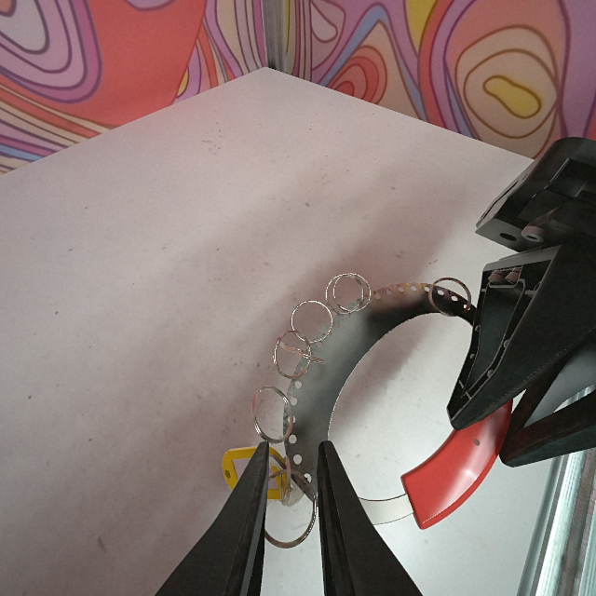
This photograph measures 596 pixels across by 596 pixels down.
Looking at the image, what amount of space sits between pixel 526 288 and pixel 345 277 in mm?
180

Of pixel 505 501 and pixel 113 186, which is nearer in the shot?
pixel 505 501

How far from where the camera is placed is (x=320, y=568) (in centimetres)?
14.9

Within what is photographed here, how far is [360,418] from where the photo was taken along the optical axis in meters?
0.191

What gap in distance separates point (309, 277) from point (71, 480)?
0.247m

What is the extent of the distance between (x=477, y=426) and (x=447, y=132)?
491 mm

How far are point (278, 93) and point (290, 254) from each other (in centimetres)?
42.1

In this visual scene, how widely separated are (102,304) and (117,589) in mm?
214

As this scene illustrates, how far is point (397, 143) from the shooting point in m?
0.392

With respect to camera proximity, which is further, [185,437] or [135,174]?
[135,174]

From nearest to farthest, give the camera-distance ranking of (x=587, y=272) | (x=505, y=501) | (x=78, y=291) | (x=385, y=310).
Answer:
(x=587, y=272), (x=385, y=310), (x=505, y=501), (x=78, y=291)

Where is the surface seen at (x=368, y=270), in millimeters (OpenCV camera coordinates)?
(78, -30, 264)

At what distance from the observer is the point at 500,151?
383mm

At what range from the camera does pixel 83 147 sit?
382 millimetres

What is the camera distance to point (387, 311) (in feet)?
0.460

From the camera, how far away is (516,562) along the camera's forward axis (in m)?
0.151

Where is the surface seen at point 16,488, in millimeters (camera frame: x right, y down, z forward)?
(-198, 134, 168)

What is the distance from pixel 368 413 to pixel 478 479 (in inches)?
3.84

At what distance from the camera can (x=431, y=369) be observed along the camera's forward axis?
0.210 meters

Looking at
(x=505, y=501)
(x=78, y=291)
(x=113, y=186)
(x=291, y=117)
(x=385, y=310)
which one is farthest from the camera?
(x=291, y=117)

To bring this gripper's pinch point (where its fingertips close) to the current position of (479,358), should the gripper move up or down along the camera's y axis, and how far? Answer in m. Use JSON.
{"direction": "up", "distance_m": 0.033}

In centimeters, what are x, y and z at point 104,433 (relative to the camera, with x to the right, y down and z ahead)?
(-15.0, 10.5, 18.5)

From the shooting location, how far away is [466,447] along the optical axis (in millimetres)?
104

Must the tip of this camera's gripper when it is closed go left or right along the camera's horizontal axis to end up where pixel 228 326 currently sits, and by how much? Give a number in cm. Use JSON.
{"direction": "left", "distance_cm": 6.5}

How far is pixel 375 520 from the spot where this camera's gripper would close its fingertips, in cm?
4.3

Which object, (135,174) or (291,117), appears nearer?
(135,174)

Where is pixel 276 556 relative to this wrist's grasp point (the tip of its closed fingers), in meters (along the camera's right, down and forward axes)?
(-0.012, 0.103, 0.060)
